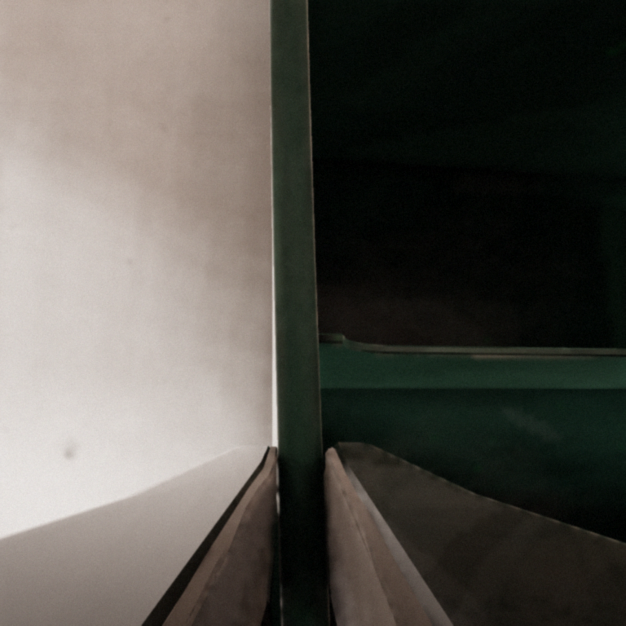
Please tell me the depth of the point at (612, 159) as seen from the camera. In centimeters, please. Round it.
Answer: 15cm
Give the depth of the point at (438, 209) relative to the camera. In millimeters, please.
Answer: 155mm
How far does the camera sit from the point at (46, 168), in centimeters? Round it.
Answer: 14cm
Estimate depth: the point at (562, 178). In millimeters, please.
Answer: 163mm
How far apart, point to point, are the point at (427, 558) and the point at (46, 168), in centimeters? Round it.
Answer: 14cm
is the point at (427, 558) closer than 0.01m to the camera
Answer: nope
